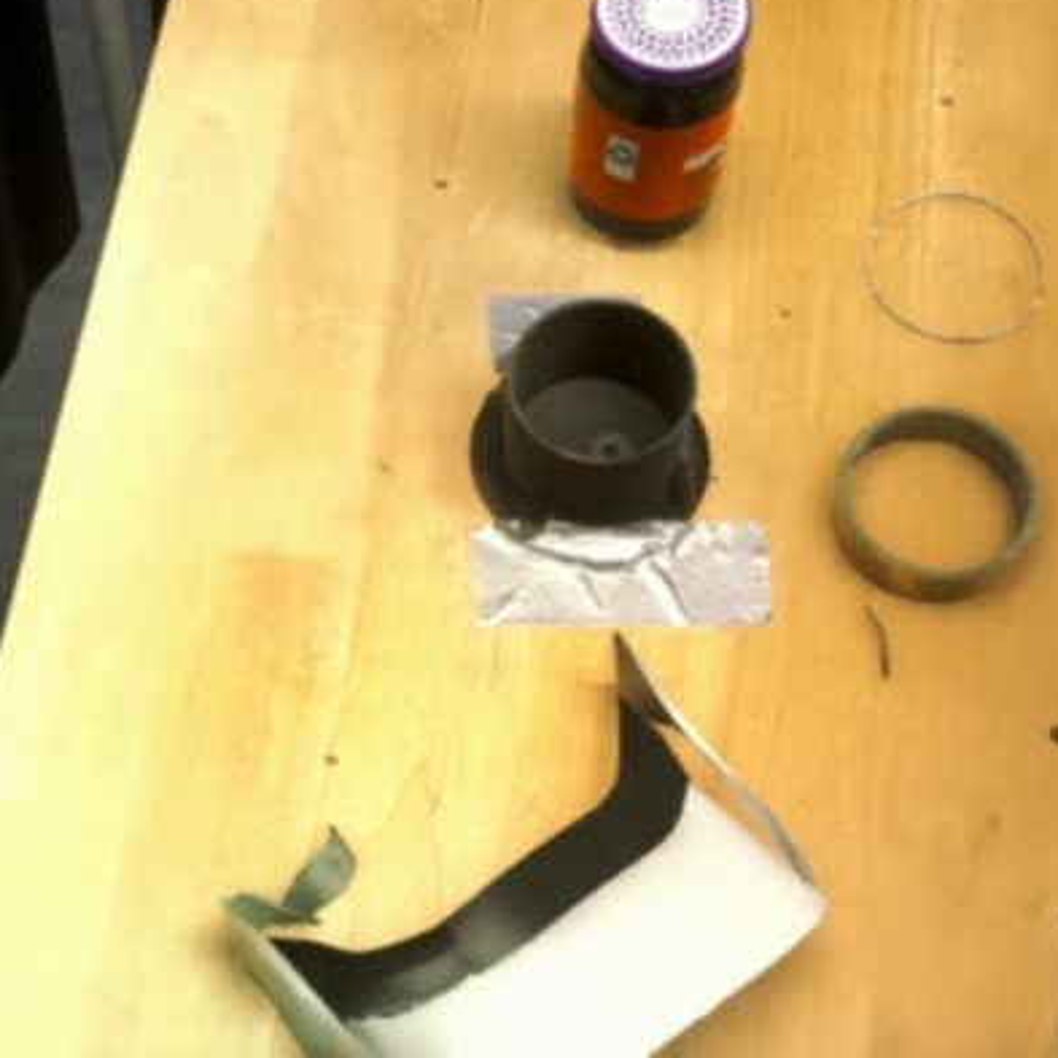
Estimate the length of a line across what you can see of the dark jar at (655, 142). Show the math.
Physical size ≈ 7.0 cm
Edge pixels: (568, 130), (726, 152)
Size in pixels = √((726 - 568)² + (152 - 130)²) = 160 px
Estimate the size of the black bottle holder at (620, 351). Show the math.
Physical size ≈ 9.9 cm
Edge pixels: (573, 301), (600, 530)
Size in pixels = √((600 - 573)² + (530 - 301)²) = 231 px
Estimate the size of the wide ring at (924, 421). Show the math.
Physical size ≈ 8.7 cm
Edge pixels: (888, 593), (977, 416)
Size in pixels = √((977 - 888)² + (593 - 416)²) = 198 px
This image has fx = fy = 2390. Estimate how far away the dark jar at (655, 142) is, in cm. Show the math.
Depth = focal length × physical size / size in pixels = 2390 × 7.0 / 160 = 104.6 cm
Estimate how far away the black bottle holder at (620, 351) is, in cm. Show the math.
Depth = focal length × physical size / size in pixels = 2390 × 9.9 / 231 = 102.4 cm
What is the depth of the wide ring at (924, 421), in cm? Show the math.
Depth = focal length × physical size / size in pixels = 2390 × 8.7 / 198 = 105.0 cm
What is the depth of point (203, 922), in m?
0.968
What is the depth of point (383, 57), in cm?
115.5
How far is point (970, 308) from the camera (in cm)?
107.6
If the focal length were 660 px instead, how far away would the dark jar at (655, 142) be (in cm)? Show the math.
Depth = focal length × physical size / size in pixels = 660 × 7.0 / 160 = 28.9 cm
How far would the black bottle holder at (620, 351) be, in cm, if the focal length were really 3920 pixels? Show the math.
Depth = focal length × physical size / size in pixels = 3920 × 9.9 / 231 = 168.0 cm
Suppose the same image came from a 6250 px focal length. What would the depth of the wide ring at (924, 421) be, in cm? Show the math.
Depth = focal length × physical size / size in pixels = 6250 × 8.7 / 198 = 274.6 cm
